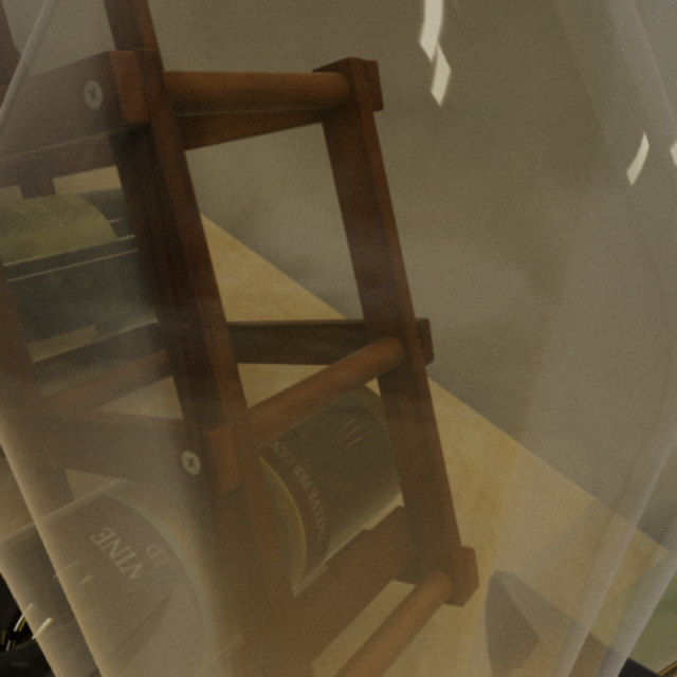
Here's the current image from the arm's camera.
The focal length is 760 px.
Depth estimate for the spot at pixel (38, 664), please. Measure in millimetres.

Its depth is about 88mm.

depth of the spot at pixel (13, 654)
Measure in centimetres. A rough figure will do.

Close to 9cm.

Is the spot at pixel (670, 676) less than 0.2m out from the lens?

no

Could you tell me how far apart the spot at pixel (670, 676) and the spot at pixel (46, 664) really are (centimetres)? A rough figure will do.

I get 35cm.

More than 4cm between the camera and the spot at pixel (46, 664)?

yes

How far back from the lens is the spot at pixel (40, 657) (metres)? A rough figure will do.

Looks like 0.09m.

